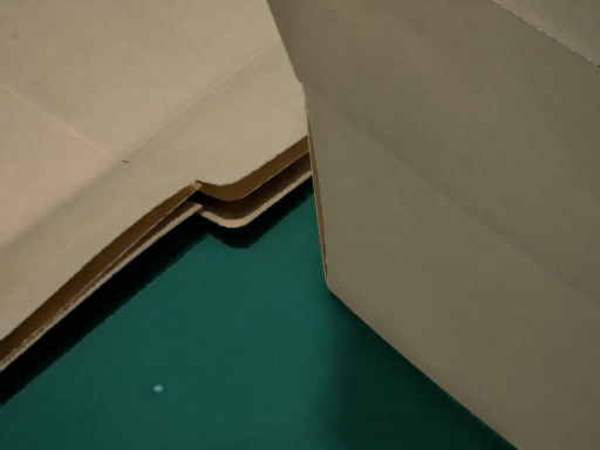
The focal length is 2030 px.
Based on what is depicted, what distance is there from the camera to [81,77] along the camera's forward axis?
702mm

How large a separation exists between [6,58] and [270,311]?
15.0cm

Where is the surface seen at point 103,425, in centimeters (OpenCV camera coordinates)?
(-5.8, 6.0, 60.4)

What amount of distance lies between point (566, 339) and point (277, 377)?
0.381 ft

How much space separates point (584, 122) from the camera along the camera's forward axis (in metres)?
0.435

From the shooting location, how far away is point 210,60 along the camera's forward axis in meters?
0.705

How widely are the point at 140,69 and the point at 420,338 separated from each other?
164 millimetres

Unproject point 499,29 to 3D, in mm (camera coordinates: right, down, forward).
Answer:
(43, -42, 433)

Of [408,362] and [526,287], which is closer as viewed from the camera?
[526,287]

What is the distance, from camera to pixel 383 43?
491 millimetres

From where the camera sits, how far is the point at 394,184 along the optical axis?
55.3cm

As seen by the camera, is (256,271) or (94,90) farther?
(94,90)

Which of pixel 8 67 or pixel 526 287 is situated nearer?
pixel 526 287

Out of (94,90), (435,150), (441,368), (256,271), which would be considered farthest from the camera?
(94,90)

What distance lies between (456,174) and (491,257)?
3.0cm

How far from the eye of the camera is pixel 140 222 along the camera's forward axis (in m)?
0.640

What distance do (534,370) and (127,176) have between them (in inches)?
6.70

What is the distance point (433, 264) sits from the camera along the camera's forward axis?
563mm

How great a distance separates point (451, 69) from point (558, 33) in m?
0.058

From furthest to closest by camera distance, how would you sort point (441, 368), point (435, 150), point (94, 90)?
point (94, 90) > point (441, 368) > point (435, 150)

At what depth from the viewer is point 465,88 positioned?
0.471 m

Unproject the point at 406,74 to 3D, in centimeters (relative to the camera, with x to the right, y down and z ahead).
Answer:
(2.6, -3.7, 49.4)

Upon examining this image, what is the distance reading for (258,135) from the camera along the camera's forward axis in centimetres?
66.2
